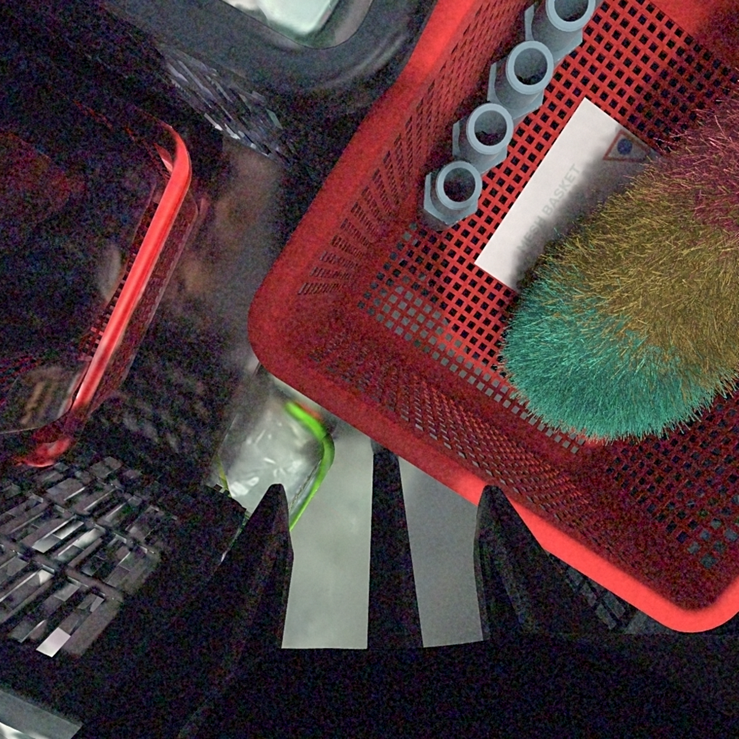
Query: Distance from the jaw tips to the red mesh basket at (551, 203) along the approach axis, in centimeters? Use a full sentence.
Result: The forward distance from the fingertips along the approach axis to the red mesh basket at (551, 203) is 22.7 cm.
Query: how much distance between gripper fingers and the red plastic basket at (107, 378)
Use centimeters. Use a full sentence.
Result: The red plastic basket at (107, 378) lies roughly 32.5 cm from the fingertips.
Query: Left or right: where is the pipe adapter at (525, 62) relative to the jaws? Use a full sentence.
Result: Compared with the jaws, the pipe adapter at (525, 62) is off to the right.
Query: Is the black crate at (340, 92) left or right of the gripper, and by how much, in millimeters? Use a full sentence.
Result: I need to move sideways to line up with the black crate at (340, 92), and the move is 13 mm to the left.
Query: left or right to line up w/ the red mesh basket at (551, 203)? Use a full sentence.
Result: Horizontally, the red mesh basket at (551, 203) is offset from the gripper to the right.
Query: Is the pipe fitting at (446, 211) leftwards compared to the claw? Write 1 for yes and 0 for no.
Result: 0
